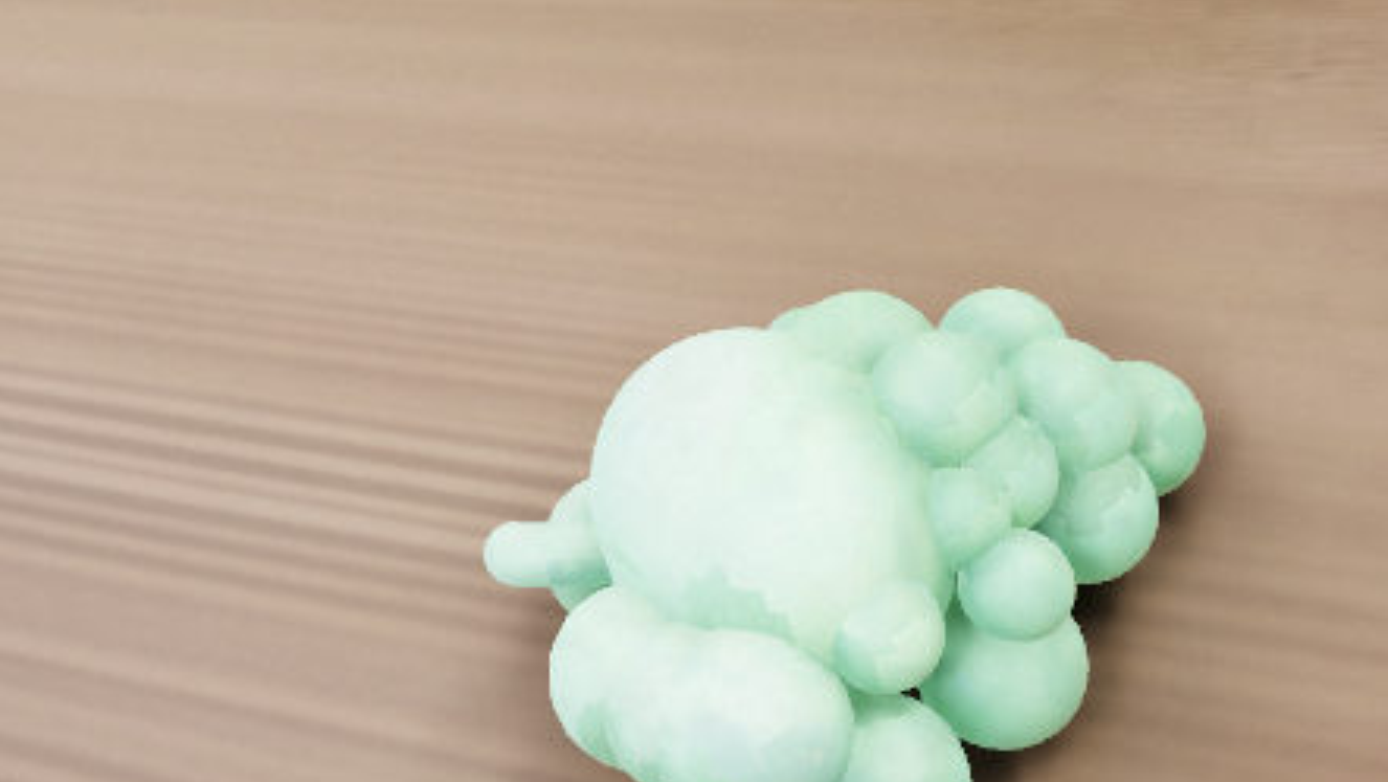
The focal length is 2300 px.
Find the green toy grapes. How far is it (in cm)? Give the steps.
Location: (962, 482)
Edges: (606, 415), (1086, 683)
Apparent size = sqrt((1086 - 606)^2 + (683 - 415)^2) = 550 px
Physical size: about 5.6 cm
Depth = focal length * physical size / apparent size = 2300 * 5.6 / 550 = 23.4 cm
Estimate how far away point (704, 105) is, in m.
0.33
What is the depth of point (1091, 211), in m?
0.29
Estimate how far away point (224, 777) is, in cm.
27.4
